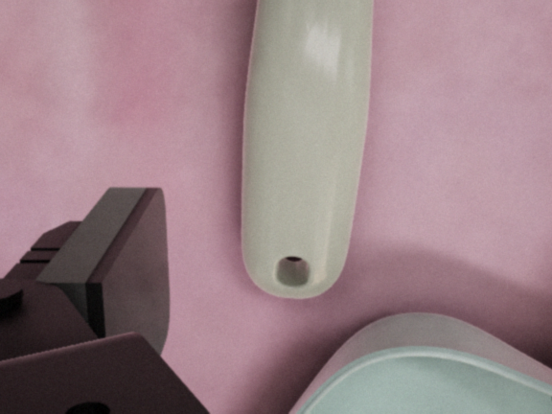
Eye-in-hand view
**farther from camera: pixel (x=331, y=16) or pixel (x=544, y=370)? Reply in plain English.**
Pixel (x=544, y=370).

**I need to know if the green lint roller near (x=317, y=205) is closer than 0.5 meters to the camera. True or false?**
True

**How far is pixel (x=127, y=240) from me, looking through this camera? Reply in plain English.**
0.09 meters or so.

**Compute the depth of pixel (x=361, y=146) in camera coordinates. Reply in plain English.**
Approximately 0.21 meters.

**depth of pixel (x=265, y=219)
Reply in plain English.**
The depth is 0.21 meters.

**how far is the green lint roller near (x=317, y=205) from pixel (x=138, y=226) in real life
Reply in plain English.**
approx 0.11 meters

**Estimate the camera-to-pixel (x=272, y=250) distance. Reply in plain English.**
Looks like 0.22 meters.

